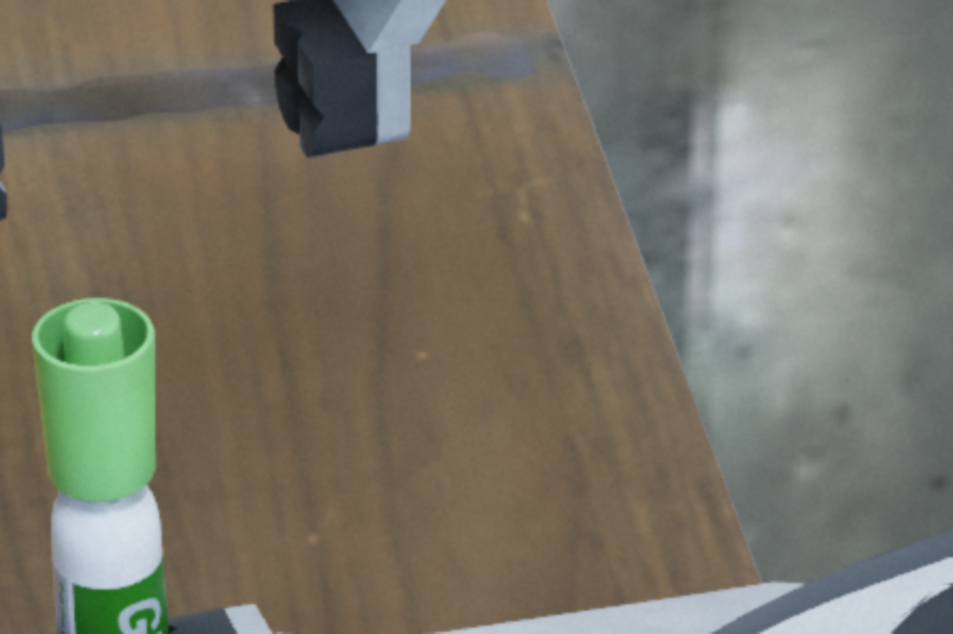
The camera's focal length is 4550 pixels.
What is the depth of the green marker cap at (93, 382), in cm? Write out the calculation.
Real size ≈ 3.0 cm
Opposite edges: (93, 298), (93, 502)
Size in pixels = 502 - 298 = 204 px
Depth = focal length × real size / size in pixels = 4550 × 3.0 / 204 = 66.9 cm
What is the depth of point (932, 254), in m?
1.39
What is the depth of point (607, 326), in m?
0.97
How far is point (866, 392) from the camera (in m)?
1.41
